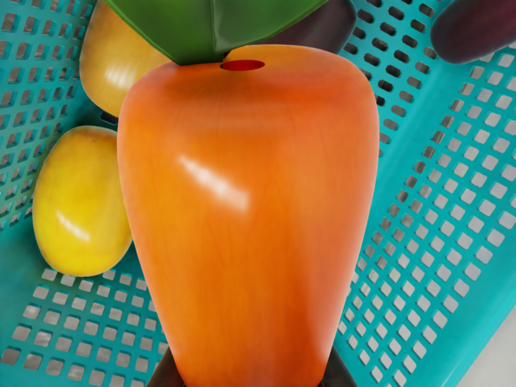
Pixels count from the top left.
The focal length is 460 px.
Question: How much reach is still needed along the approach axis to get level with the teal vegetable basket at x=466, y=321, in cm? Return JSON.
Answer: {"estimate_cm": 8.8}

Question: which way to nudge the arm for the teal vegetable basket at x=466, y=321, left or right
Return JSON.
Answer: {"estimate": "right"}

